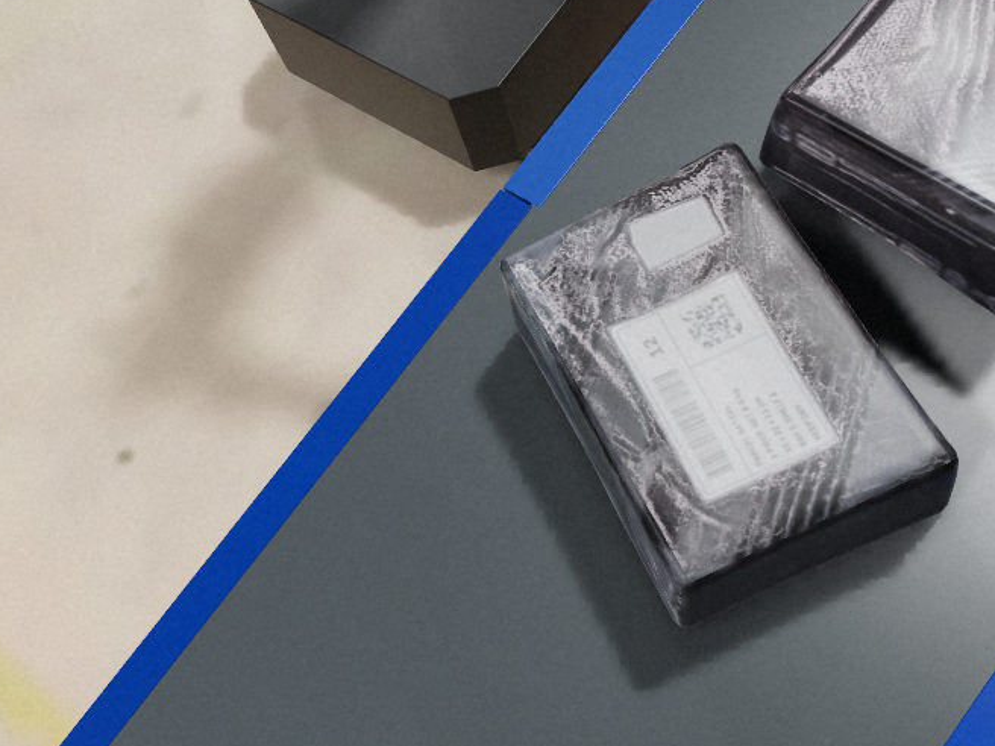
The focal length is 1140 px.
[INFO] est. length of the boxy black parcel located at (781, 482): 12.1 in
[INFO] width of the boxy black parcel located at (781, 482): 8.3 in
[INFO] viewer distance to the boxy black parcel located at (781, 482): 30.2 in
